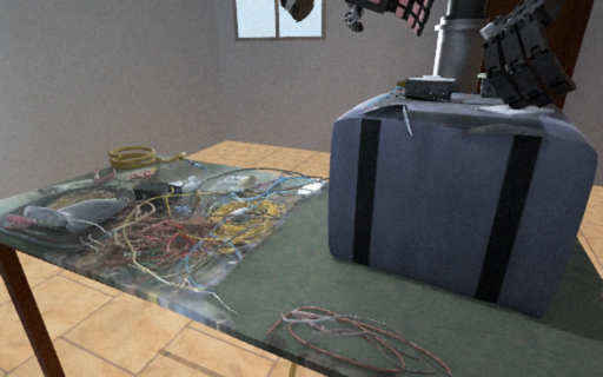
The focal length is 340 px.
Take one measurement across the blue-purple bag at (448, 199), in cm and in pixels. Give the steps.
Actual span ≈ 42.1 cm
Edges: (424, 282), (480, 97)
Span in pixels = sqrt((480 - 424)^2 + (282 - 97)^2) = 193 px
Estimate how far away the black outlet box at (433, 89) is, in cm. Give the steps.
Actual span ≈ 10.2 cm
Edges: (405, 89), (451, 90)
Span in pixels = sqrt((451 - 405)^2 + (90 - 89)^2) = 46 px
Distance = focal length * actual span / span in pixels = 340 * 10.2 / 46 = 75.4 cm
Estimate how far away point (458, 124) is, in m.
0.601
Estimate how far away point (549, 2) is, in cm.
59.7
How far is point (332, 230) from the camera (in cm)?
79.5
